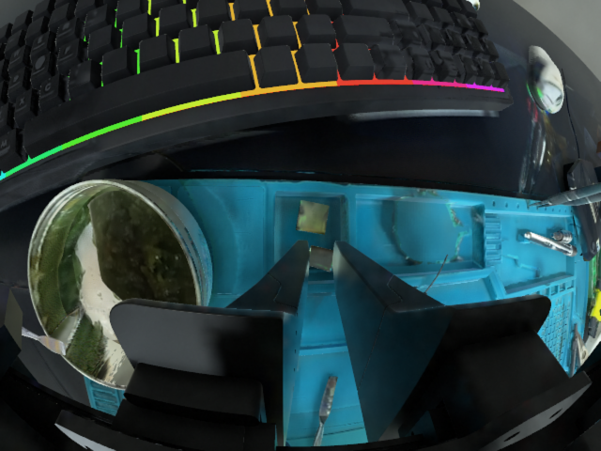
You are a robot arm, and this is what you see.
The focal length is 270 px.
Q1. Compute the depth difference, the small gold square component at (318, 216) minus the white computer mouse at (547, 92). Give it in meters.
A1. Looks like -0.037 m.

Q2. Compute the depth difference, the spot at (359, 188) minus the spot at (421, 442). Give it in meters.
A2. Looks like 0.092 m.

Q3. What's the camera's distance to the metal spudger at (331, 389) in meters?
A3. Around 0.124 m.

